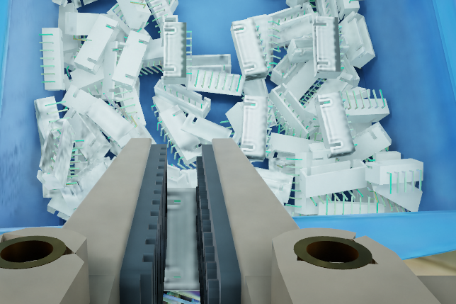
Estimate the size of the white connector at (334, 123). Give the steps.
True size ≈ 2.1 cm
Opposite edges: (327, 93), (343, 156)
Size in the image = √((343 - 327)² + (156 - 93)²) = 65 px
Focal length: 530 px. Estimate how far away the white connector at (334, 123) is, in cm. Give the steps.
Depth = focal length · true size / size in the image = 530 · 2.1 / 65 = 17.1 cm
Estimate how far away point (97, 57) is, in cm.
18.5
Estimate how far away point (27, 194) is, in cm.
15.5
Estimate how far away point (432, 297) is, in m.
0.04
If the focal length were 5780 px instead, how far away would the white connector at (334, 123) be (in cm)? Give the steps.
Depth = focal length · true size / size in the image = 5780 · 2.1 / 65 = 186.7 cm
